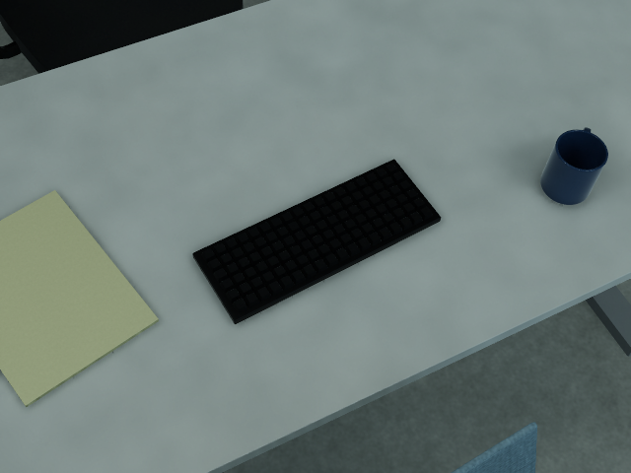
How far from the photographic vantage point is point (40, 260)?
131.1cm

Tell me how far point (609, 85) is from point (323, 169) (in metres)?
0.54

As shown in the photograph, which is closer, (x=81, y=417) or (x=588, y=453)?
(x=81, y=417)

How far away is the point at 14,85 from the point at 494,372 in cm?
120.0

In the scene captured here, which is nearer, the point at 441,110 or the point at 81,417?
the point at 81,417

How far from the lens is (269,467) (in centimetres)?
190.5

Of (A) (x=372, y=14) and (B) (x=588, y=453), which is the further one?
(B) (x=588, y=453)

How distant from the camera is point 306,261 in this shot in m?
1.32

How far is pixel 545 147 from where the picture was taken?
1485 millimetres

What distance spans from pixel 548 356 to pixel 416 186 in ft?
2.77

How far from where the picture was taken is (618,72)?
158.5 cm

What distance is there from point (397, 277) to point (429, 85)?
38.9 cm

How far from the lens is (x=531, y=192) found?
56.42 inches

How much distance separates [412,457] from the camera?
76.11 inches

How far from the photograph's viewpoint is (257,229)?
53.30 inches

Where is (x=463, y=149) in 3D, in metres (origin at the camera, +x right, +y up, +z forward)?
(0.242, 0.142, 1.473)

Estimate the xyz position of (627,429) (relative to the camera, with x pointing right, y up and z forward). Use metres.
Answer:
(0.689, -0.426, 1.994)

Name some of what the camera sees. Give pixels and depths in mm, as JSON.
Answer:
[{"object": "computer keyboard", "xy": [385, 192], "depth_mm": 1393}, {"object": "mug", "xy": [588, 158], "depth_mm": 1417}]
